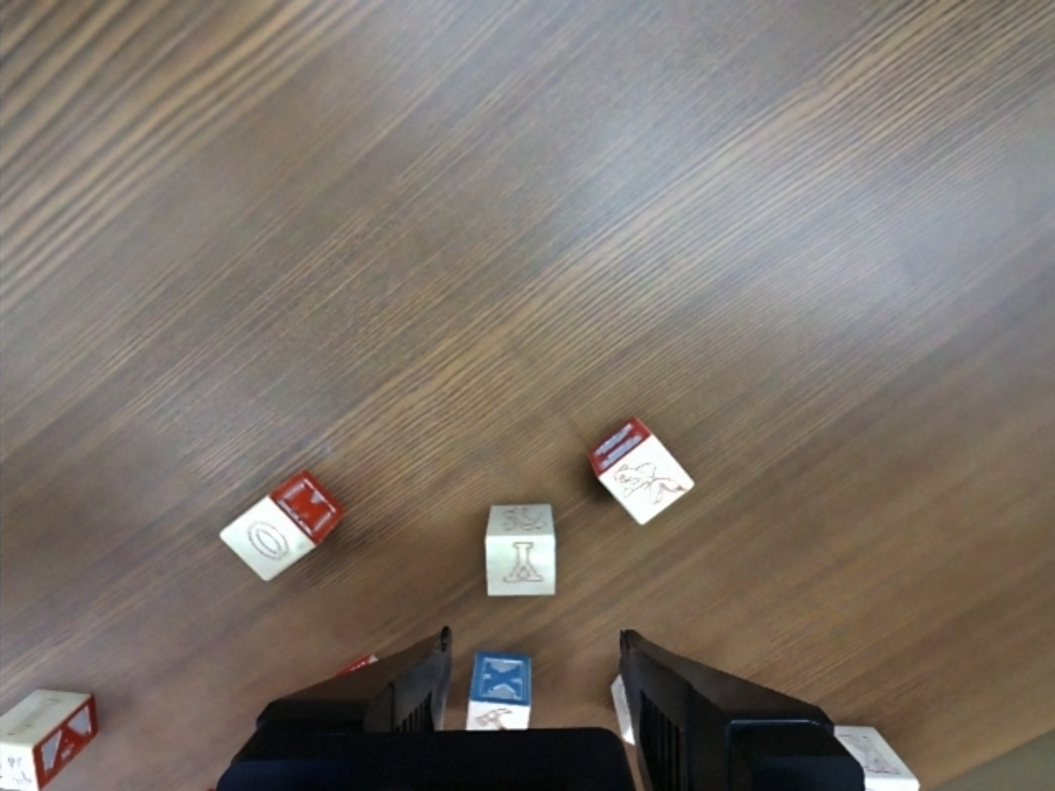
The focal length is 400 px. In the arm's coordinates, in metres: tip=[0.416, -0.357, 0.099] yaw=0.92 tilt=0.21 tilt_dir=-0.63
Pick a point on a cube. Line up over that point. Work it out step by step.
Cube: at (531, 544)
Where the gripper would land: (533, 592)
Error right in the image ≈ -0.001 m
Error up in the image ≈ 0.024 m
Image right, in the arm's axes = (cos(yaw), sin(yaw)) = (cos(0.92), sin(0.92)) = (0.606, 0.796)
Image up, in the arm's axes = (-sin(yaw), cos(yaw)) = (-0.796, 0.606)
Move = error right · image right + error up · image up = -0.001 · (0.606, 0.796) + 0.024 · (-0.796, 0.606) = (-0.020, 0.014) m
Goal = tip + move = (0.416, -0.357) + (-0.020, 0.014) = (0.396, -0.343) m
Distance to move = √((-0.020)² + 0.014²) = 0.024 m
Already lined up (within 0.02 m)? 0.024 ≥ 0.02, so no
